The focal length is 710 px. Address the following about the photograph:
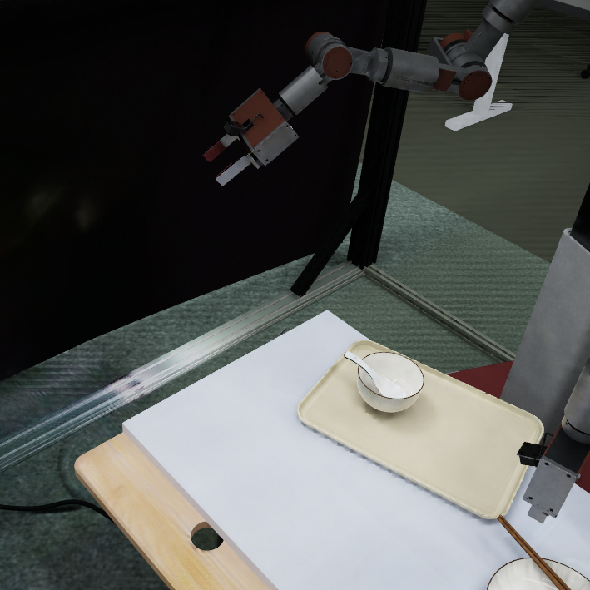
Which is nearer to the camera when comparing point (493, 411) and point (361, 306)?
point (493, 411)

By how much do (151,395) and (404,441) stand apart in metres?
1.060

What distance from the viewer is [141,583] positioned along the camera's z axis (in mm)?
1614

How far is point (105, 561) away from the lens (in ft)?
5.411

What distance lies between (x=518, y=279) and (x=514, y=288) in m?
0.071

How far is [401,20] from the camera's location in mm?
2106

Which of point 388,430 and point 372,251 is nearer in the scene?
point 388,430

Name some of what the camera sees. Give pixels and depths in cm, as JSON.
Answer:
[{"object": "white soup spoon", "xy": [387, 387], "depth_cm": 127.6}, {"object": "brown wooden chopstick", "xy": [517, 534], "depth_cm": 104.3}]

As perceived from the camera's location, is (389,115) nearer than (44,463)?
No

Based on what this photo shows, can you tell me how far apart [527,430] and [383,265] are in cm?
151.2

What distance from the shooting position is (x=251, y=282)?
256.4 centimetres

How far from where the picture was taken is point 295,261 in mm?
2696

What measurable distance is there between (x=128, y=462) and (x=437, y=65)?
93.7 centimetres

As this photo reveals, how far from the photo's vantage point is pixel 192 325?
7.690 feet

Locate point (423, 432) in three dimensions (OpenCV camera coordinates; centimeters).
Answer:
(22.1, 23.7, 123.1)

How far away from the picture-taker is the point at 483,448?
1.216 m

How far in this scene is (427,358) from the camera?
91.45 inches

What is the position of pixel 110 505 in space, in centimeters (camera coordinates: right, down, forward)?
(-28.1, 32.0, 108.2)
